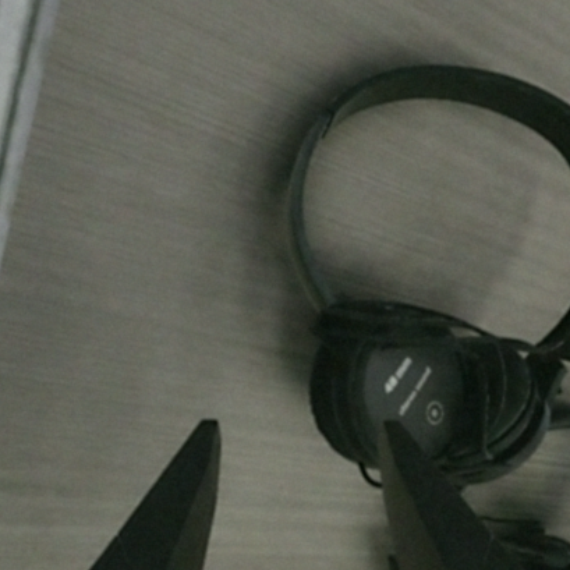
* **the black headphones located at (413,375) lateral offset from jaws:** Right 4.8 centimeters
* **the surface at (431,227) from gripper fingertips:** 17.0 centimeters
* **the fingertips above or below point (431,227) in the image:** Below
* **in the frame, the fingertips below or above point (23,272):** Below
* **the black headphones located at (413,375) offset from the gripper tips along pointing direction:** 6.3 centimeters
